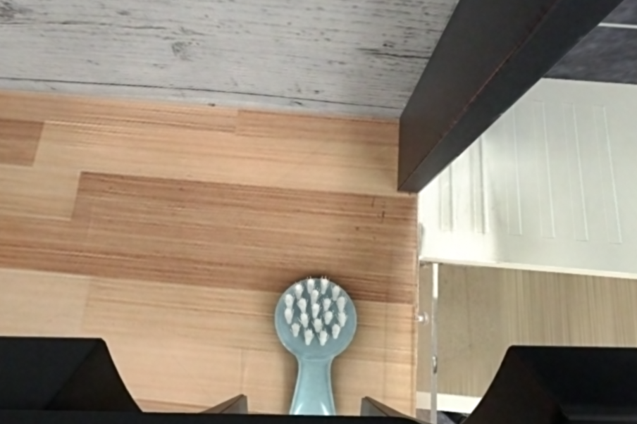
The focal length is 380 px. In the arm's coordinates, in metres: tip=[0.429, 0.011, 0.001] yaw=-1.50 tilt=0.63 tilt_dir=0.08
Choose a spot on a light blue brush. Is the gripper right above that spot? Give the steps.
Light blue brush: at (322, 306)
Where the gripper would land: (305, 379)
Offset right in the image ≈ 0.008 m
Offset up in the image ≈ 0.036 m
Image right, in the arm's axes = (cos(yaw), sin(yaw)) = (cos(-1.50), sin(-1.50)) = (0.071, -0.997)
Image up, in the arm's axes = (-sin(yaw), cos(yaw)) = (0.997, 0.071)
Move = offset right × image right + offset up × image up = 0.008 × (0.071, -0.997) + 0.036 × (0.997, 0.071) = (0.036, -0.005) m
Target = tip + move = (0.429, 0.011) + (0.036, -0.005) = (0.465, 0.006) m
Length of the move = √(0.036² + (-0.005)²) = 0.036 m
Lined up (within 0.02 m)? 0.036 ≥ 0.02, so no
